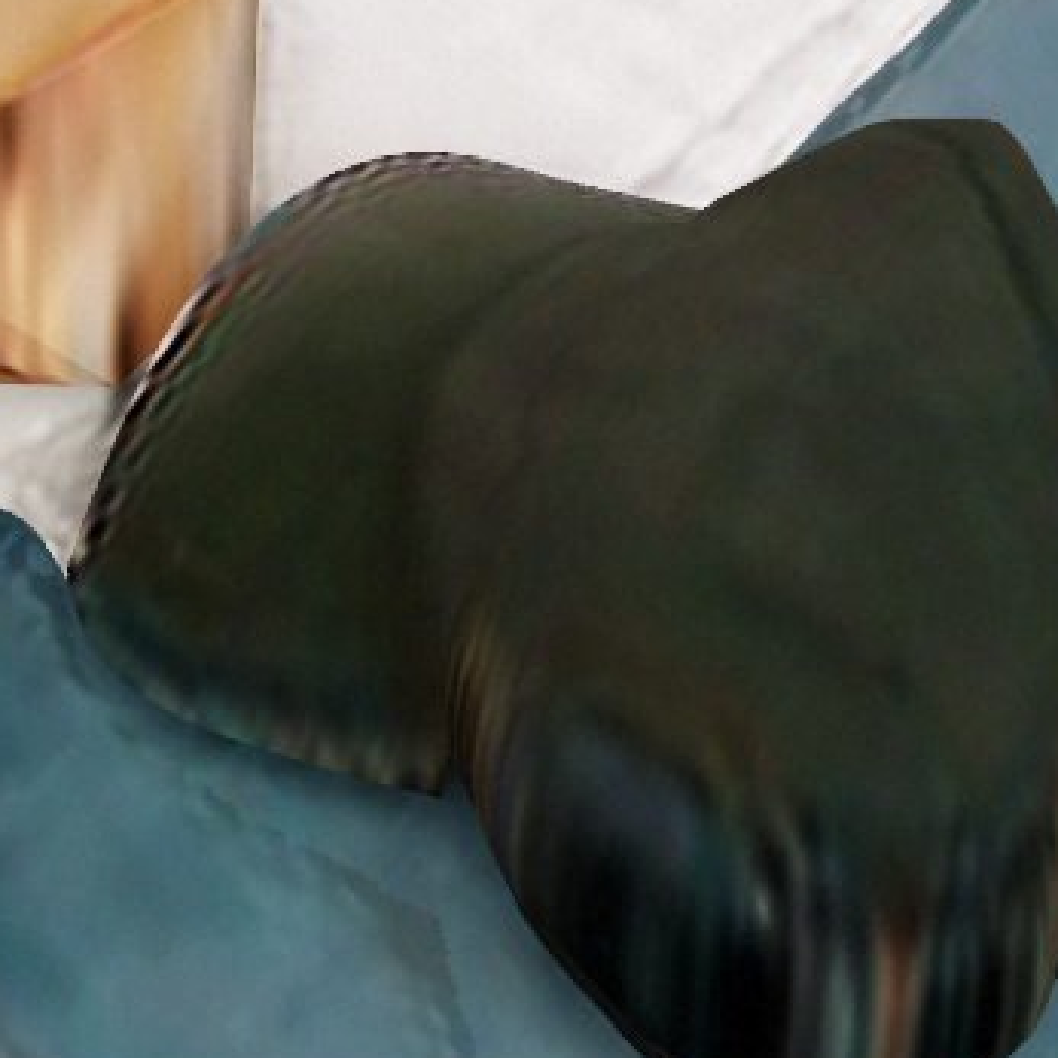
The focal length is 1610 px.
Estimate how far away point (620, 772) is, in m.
0.270
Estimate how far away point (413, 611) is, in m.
0.315
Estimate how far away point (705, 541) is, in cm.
27.2
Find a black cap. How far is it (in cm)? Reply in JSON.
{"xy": [565, 483], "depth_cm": 28.9}
